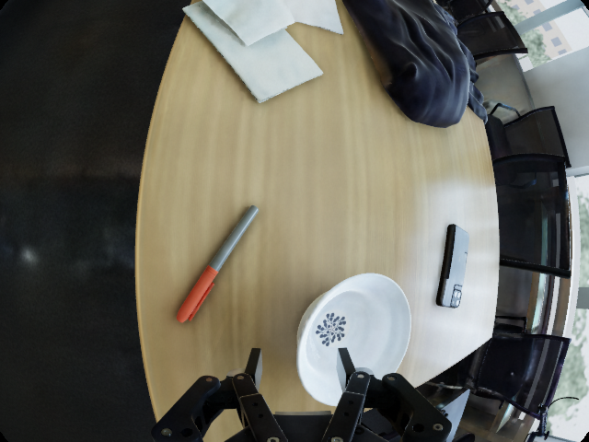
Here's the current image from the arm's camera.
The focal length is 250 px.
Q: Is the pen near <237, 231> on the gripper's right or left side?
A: left
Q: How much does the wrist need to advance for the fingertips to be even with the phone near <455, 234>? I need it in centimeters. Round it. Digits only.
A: 21
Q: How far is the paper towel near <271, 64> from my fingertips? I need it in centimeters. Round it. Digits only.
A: 32
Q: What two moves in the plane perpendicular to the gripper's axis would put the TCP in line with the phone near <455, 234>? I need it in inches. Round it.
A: right 11, up 3
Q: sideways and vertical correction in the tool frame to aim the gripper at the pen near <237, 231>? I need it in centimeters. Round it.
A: left 6, up 9
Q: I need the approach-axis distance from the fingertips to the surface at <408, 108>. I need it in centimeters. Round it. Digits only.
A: 18
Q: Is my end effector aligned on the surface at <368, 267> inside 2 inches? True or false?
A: false
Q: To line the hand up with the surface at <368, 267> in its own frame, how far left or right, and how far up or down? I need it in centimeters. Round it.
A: right 9, up 4
